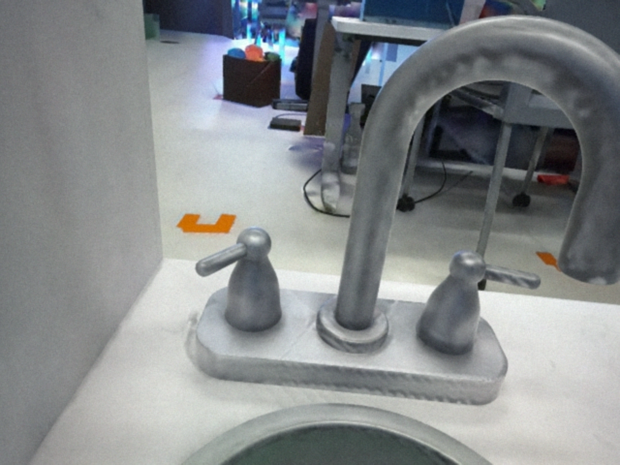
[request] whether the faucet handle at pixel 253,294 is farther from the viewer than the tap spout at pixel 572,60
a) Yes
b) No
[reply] a
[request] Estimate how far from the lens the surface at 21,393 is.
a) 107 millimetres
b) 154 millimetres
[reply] b
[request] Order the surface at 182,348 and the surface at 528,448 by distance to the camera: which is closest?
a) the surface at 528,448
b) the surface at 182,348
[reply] a
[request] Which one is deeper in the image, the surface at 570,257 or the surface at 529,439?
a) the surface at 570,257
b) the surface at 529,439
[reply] b
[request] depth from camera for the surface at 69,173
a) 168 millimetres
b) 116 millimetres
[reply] a
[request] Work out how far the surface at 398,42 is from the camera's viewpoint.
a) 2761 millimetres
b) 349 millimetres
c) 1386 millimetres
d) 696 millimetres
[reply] c
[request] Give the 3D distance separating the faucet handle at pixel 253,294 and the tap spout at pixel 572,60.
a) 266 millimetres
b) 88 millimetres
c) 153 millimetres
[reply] c
